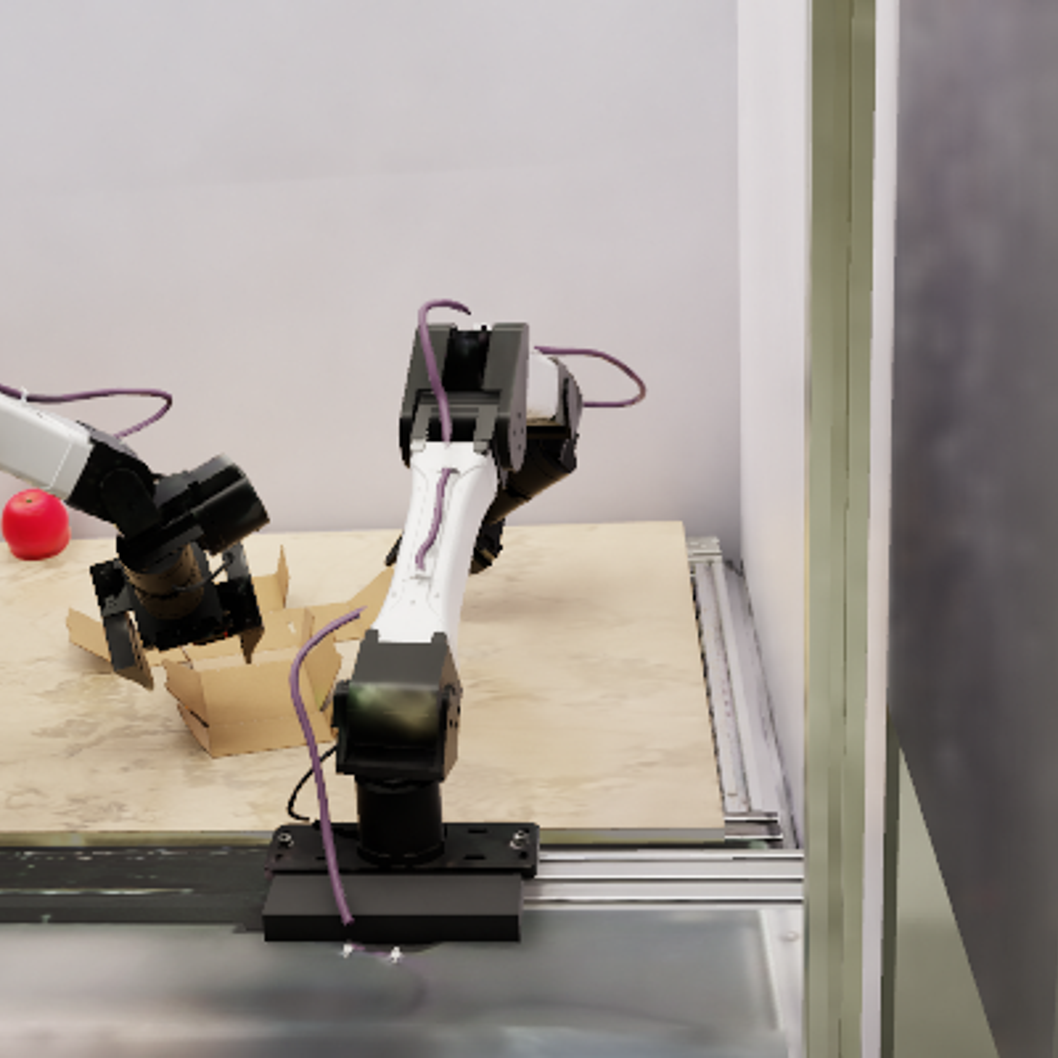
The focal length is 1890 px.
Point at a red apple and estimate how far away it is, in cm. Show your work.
Location: (40, 538)
Endpoints: (0, 525), (68, 525)
Size in the image = 68 - 0 = 68 px
Actual size ≈ 7.6 cm
Depth = focal length · actual size / size in the image = 1890 · 7.6 / 68 = 211.2 cm
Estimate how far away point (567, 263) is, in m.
2.03
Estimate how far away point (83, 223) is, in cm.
208.5
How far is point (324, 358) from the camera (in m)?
2.10
